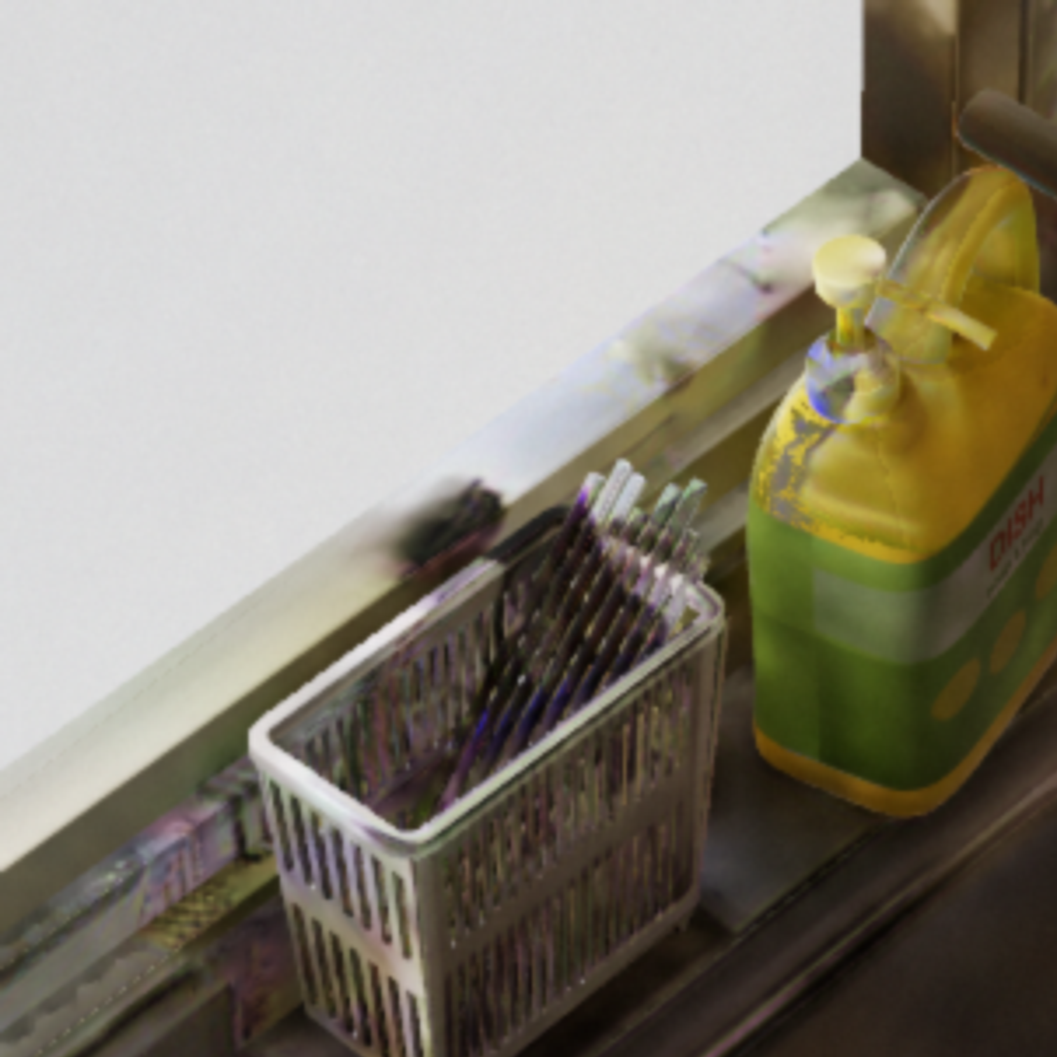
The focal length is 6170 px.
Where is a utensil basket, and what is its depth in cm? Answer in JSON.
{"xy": [589, 911], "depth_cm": 225.5}
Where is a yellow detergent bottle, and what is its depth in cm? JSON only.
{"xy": [974, 551], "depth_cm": 227.9}
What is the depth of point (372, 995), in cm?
222.6
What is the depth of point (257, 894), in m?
2.236
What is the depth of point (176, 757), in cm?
220.2
